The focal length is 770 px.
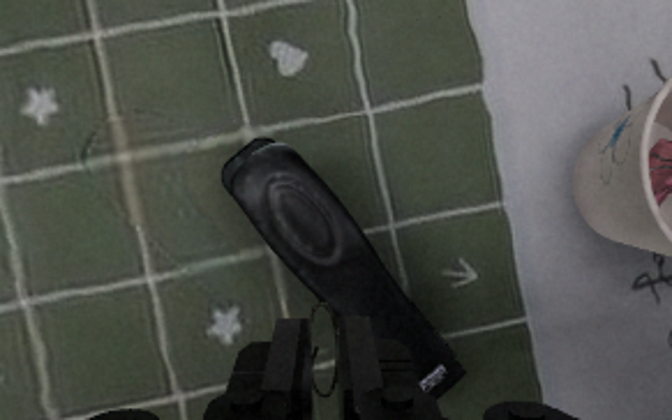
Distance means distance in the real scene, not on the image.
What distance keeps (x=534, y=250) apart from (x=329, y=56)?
0.118 m

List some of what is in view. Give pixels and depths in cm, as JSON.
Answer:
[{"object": "black stapler", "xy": [333, 261], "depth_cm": 26.2}, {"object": "pink binder clip", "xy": [666, 169], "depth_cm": 31.6}]

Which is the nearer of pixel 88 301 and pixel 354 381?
pixel 354 381

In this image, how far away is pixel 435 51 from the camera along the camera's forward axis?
323 millimetres

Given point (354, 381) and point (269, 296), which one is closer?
point (354, 381)

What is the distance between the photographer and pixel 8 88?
300mm

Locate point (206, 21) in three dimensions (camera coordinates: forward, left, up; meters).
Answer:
(0.311, 0.052, 0.074)

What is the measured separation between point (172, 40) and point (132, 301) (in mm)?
105

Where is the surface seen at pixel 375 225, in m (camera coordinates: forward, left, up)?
(0.318, -0.016, -0.006)

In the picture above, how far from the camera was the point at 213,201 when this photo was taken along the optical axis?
0.310 metres

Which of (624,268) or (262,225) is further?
(624,268)

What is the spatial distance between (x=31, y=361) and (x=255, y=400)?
0.714 ft

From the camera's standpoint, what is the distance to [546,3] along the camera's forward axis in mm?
329

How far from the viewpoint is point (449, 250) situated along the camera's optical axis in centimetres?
32.2

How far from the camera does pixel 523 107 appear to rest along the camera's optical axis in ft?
1.073

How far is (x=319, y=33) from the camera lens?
317 millimetres

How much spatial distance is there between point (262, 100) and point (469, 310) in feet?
0.401

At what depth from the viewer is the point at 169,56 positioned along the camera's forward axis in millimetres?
308
